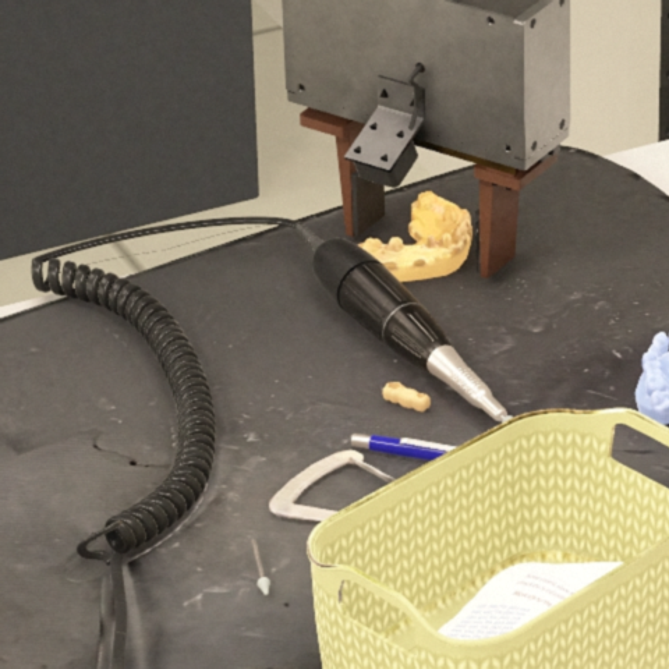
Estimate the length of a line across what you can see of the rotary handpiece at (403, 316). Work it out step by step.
Physical size ≈ 2.7 cm
Opposite edges: (380, 340), (419, 301)
Size in pixels = √((419 - 380)² + (340 - 301)²) = 55 px
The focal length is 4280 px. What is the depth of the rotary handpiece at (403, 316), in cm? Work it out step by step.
Depth = focal length × physical size / size in pixels = 4280 × 2.7 / 55 = 210.1 cm
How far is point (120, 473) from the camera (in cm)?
202.7
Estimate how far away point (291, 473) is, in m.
2.03
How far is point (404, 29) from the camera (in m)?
2.12
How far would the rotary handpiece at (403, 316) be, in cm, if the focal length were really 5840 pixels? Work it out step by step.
Depth = focal length × physical size / size in pixels = 5840 × 2.7 / 55 = 286.7 cm
